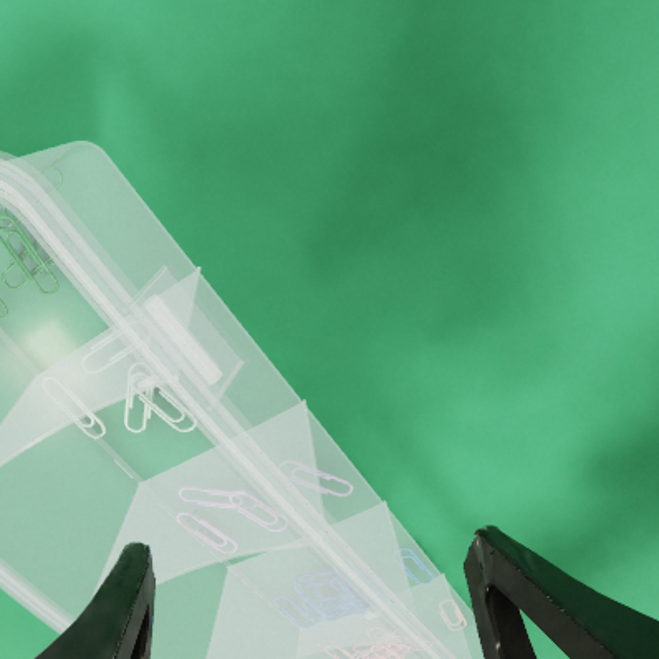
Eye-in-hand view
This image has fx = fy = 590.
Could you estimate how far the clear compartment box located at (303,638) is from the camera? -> 13.7cm or so.
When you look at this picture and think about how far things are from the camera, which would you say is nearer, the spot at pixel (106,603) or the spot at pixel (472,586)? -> Going with the spot at pixel (106,603).
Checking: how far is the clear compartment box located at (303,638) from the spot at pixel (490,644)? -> My estimate is 4.7cm.
